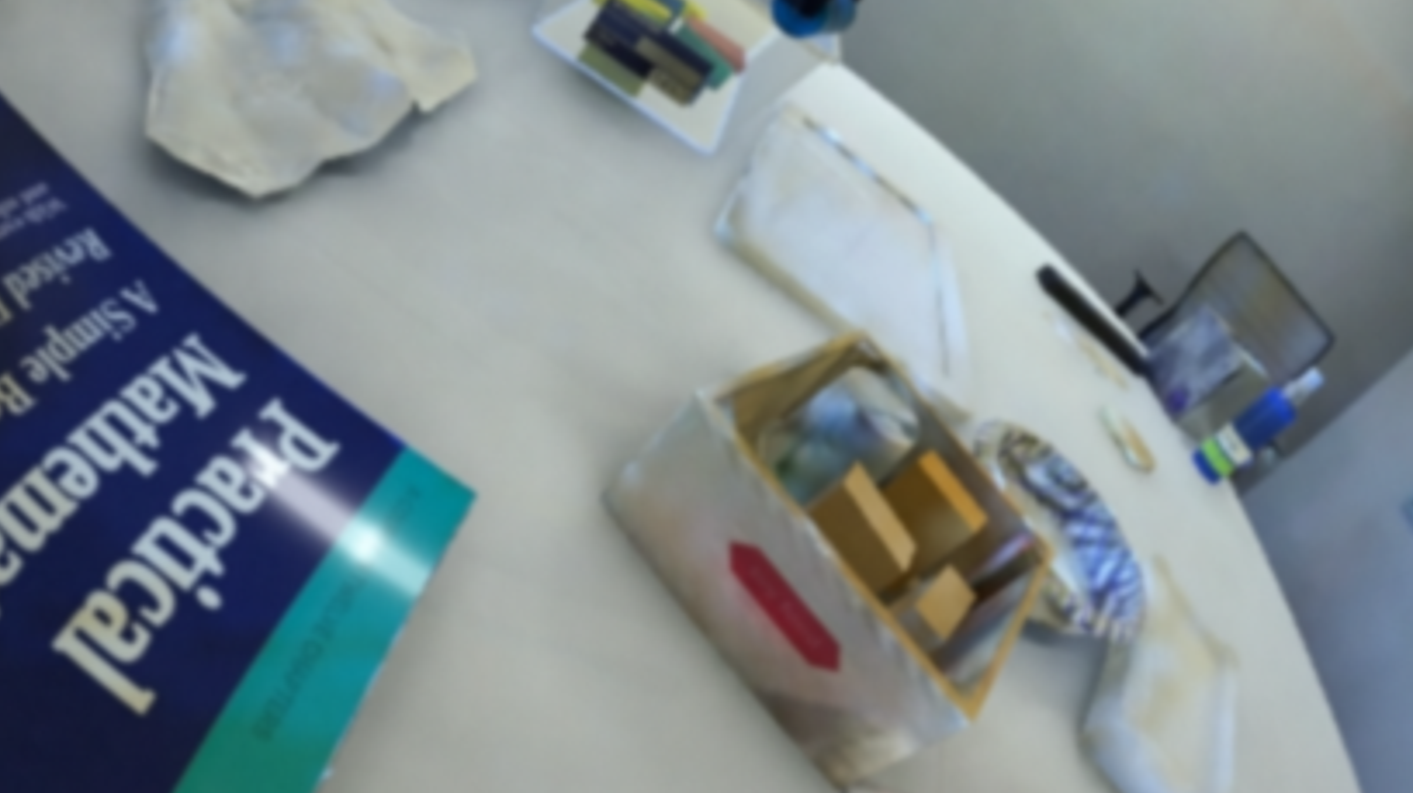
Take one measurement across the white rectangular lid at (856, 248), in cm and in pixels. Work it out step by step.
Real size ≈ 20.6 cm
Endpoints: (748, 165), (965, 332)
Size in pixels = sqrt((965 - 748)^2 + (332 - 165)^2) = 274 px
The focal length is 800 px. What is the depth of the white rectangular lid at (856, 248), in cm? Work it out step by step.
Depth = focal length * real size / size in pixels = 800 * 20.6 / 274 = 60.1 cm
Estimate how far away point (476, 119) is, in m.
0.381
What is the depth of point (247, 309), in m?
0.217
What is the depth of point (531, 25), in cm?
50.4
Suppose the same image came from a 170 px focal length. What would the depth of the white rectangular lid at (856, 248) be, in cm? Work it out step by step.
Depth = focal length * real size / size in pixels = 170 * 20.6 / 274 = 12.8 cm
